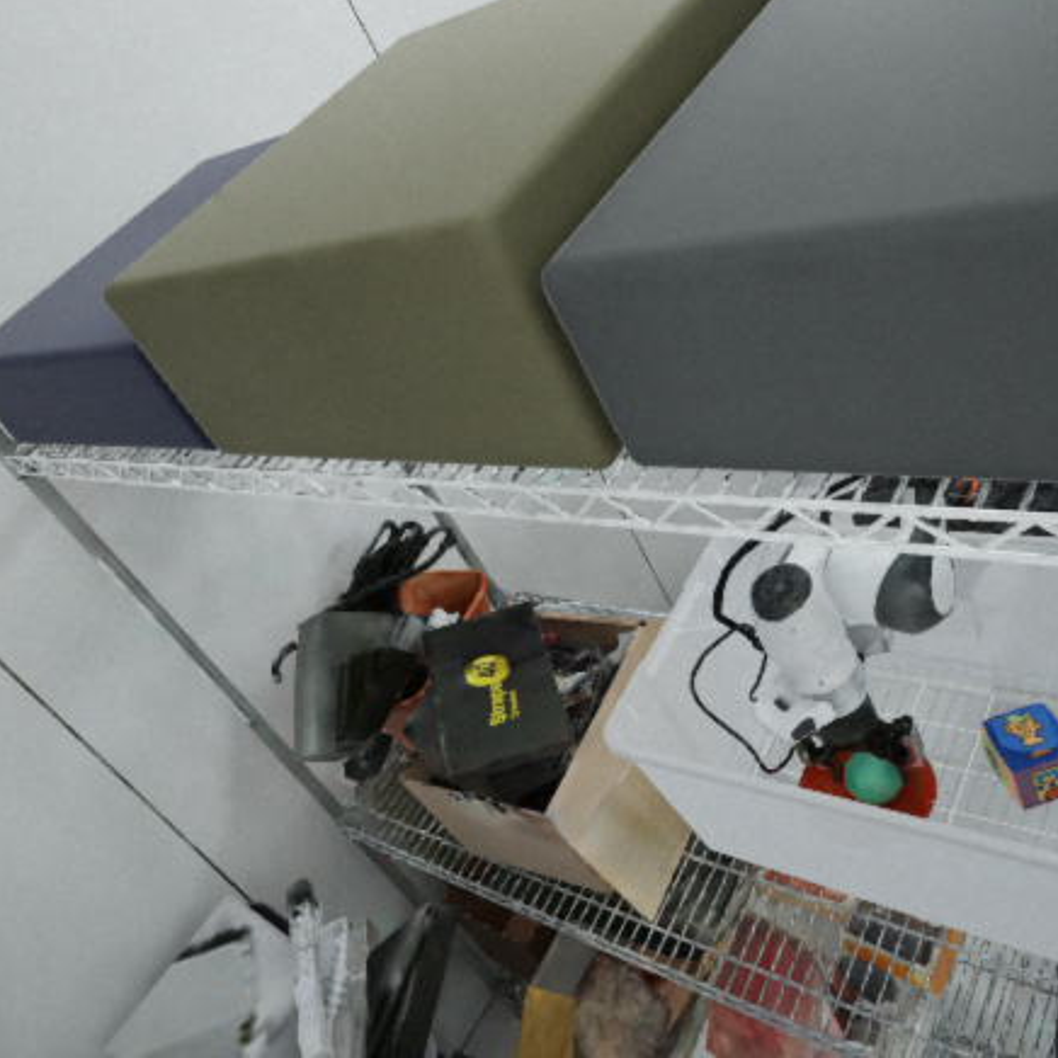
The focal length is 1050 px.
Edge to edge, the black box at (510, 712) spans 0.5 ft.
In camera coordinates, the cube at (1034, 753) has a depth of 3.8 ft.
